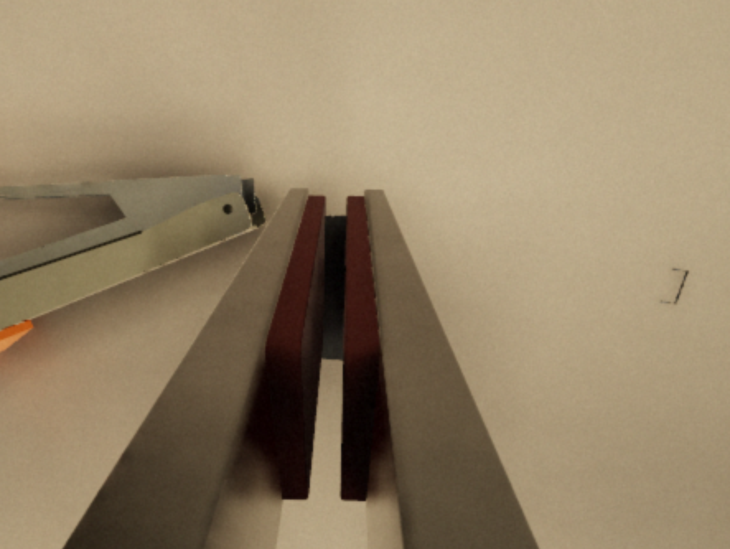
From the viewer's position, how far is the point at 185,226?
3.20 inches

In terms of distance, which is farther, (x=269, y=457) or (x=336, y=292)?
(x=336, y=292)

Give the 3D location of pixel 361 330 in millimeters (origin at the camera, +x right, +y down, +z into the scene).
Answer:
(0, 5, 34)

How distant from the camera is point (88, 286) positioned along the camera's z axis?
0.082 metres

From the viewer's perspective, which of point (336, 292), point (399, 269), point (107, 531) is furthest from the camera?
point (336, 292)

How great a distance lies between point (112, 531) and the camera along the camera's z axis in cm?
1.7

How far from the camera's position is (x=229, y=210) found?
81mm

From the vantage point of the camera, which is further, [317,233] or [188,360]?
[317,233]

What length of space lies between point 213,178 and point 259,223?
0.060ft

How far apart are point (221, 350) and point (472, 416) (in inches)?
0.75

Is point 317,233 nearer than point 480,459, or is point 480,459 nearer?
point 480,459

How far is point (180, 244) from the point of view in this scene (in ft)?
0.269

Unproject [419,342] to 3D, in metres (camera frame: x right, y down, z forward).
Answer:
(0.004, 0.006, 0.032)

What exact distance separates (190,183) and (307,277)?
2.14 inches

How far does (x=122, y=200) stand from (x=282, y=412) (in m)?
0.071

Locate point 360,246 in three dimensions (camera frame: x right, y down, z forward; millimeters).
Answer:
(-1, -4, 49)

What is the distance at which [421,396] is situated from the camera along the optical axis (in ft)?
0.086

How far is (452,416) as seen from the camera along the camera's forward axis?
0.082 ft

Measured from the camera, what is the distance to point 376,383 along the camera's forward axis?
33 mm

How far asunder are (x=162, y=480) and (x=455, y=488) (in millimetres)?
16

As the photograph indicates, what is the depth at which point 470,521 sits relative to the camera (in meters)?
0.019

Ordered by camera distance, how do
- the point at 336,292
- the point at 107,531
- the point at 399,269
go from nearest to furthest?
the point at 107,531
the point at 399,269
the point at 336,292
